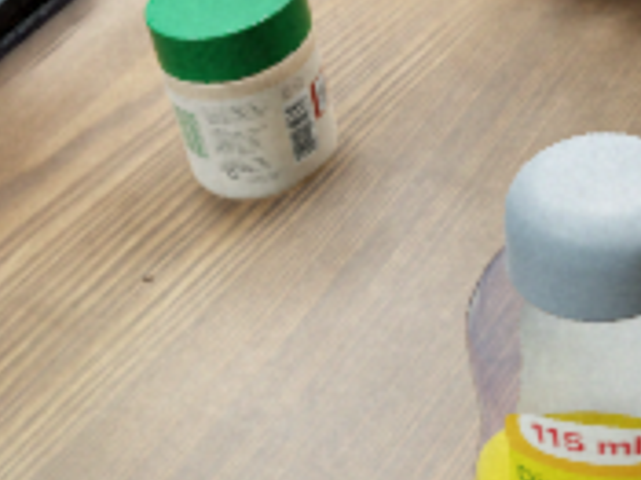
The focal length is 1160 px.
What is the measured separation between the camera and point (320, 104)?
0.48 meters

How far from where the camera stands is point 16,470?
1.344 ft

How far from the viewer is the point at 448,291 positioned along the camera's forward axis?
0.44 meters

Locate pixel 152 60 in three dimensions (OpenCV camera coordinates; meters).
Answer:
(-0.088, -0.093, 0.601)

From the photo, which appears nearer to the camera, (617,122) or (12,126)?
(617,122)

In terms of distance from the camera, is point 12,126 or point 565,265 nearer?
point 565,265

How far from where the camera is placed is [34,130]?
1.886 ft

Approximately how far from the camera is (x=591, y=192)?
220 millimetres

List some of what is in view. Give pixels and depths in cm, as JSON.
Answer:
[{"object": "jar", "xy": [287, 119], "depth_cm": 47.2}, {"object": "clear bottle", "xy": [620, 478], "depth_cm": 25.3}]

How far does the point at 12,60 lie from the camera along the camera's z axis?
24.82 inches

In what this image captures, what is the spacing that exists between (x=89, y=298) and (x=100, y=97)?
0.489 feet

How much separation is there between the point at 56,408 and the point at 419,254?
152 millimetres

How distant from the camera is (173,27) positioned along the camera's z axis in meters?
0.45

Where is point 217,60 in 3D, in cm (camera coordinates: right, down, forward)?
(-4.0, -6.8, 44.8)

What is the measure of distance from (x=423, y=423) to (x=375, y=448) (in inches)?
0.73

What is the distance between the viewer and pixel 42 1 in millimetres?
653

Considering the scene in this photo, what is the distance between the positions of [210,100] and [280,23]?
40mm
